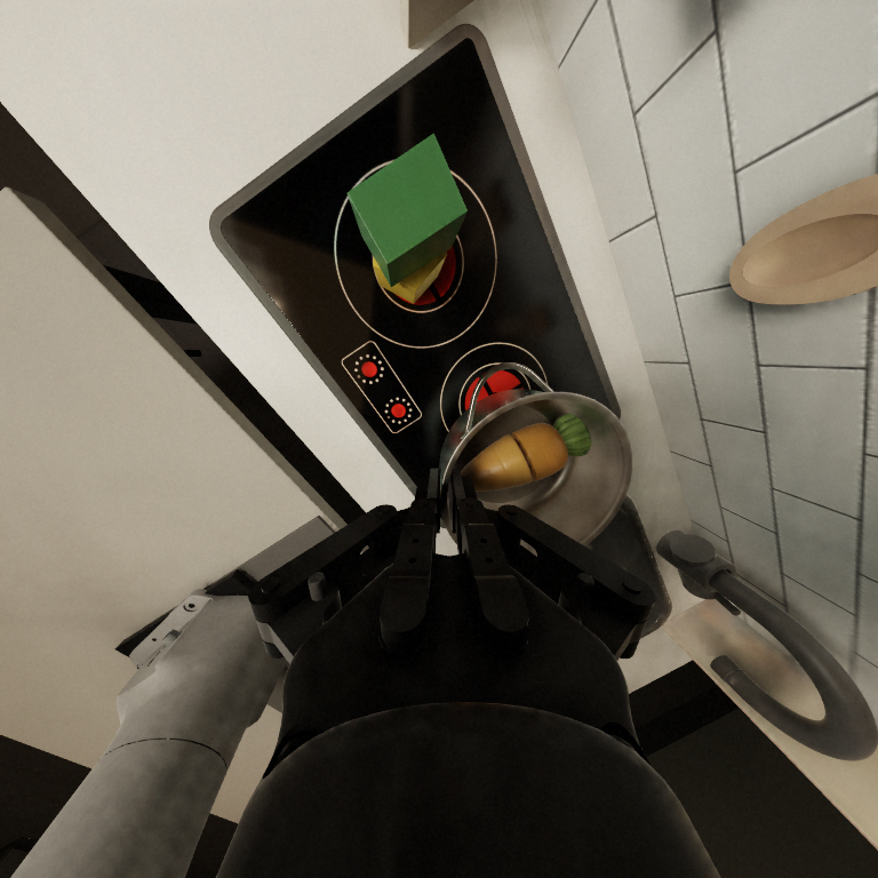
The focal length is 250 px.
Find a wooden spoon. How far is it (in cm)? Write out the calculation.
Pixel: (815, 242)
Edge pixels: (796, 207), (828, 300)
Span in the image = sqrt((828 - 796)^2 + (300 - 207)^2) = 98 px
Physical span ≈ 3.7 cm
Distance from the camera = focal length * physical span / span in the image = 250 * 3.7 / 98 = 9.4 cm
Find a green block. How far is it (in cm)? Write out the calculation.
Pixel: (393, 200)
Edge pixels: (364, 241), (454, 182)
Span in the image = sqrt((454 - 364)^2 + (241 - 182)^2) = 108 px
Physical span ≈ 4.4 cm
Distance from the camera = focal length * physical span / span in the image = 250 * 4.4 / 108 = 10.2 cm
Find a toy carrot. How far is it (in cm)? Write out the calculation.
Pixel: (511, 461)
Edge pixels: (483, 450), (507, 488)
Span in the image = sqrt((507 - 483)^2 + (488 - 450)^2) = 45 px
Physical span ≈ 3.0 cm
Distance from the camera = focal length * physical span / span in the image = 250 * 3.0 / 45 = 16.7 cm
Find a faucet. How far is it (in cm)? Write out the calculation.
Pixel: (692, 561)
Edge pixels: (680, 576), (711, 543)
Span in the image = sqrt((711 - 680)^2 + (576 - 543)^2) = 45 px
Physical span ≈ 4.8 cm
Distance from the camera = focal length * physical span / span in the image = 250 * 4.8 / 45 = 26.7 cm
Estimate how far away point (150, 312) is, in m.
0.352
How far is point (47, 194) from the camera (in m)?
0.527
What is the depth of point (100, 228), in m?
0.553
